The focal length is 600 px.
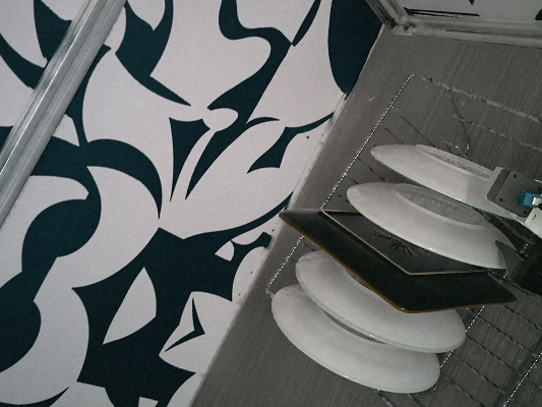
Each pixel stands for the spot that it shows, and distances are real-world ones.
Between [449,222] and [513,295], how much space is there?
0.366 feet

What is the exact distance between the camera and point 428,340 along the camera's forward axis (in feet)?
1.948

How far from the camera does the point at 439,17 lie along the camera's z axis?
964 millimetres

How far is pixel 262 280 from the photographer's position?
2.998ft

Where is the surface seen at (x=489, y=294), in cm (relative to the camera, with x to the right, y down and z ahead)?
(22.2, 9.3, 60.5)

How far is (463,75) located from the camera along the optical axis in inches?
32.95

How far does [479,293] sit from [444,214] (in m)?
0.093

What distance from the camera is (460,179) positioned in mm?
595

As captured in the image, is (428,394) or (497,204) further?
(428,394)

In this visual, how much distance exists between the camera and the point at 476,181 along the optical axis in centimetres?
60.0

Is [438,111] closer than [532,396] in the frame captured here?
No

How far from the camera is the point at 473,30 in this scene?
913mm

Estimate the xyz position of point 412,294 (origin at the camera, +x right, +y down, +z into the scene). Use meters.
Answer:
(0.127, 0.082, 0.535)

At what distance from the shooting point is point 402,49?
0.925 meters

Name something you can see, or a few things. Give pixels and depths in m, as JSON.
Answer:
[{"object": "white plate", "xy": [420, 164], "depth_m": 0.612}, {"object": "metal wire dish rack", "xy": [478, 314], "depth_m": 0.667}]

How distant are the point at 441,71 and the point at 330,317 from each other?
0.425 m

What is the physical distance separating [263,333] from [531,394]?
377mm

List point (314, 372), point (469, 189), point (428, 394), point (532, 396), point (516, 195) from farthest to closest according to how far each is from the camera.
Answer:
point (314, 372) > point (428, 394) > point (532, 396) > point (469, 189) > point (516, 195)
